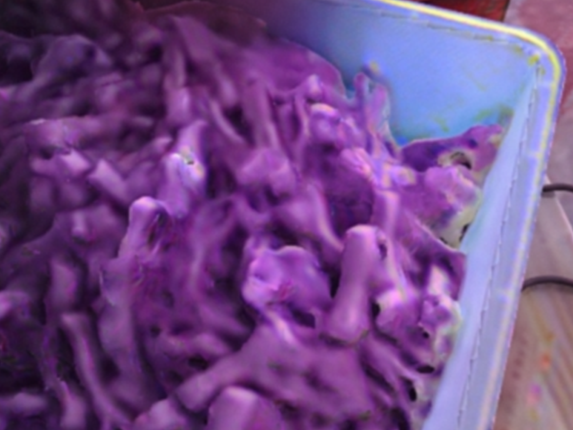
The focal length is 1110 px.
depth reading for the spot at (228, 162): 19.6 inches
the dark cord at (556, 278) camera depth: 24.4 inches
viewer distance to the spot at (229, 195): 19.3 inches
the spot at (464, 280) camera distance: 20.4 inches
the spot at (59, 267) distance to camera: 18.0 inches
the spot at (392, 63) z-depth: 21.9 inches
camera-to-spot at (83, 17) distance: 22.1 inches
